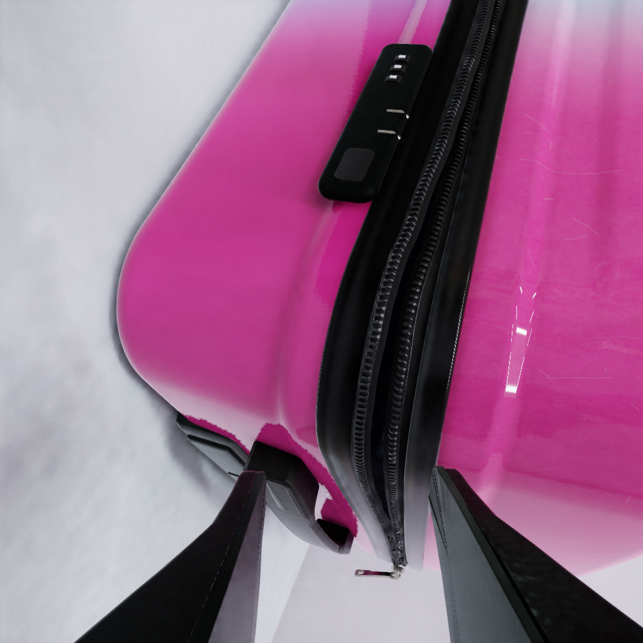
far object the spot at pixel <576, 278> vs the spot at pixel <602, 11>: the spot at pixel <602, 11>
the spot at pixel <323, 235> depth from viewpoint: 19 cm
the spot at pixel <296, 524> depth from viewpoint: 29 cm
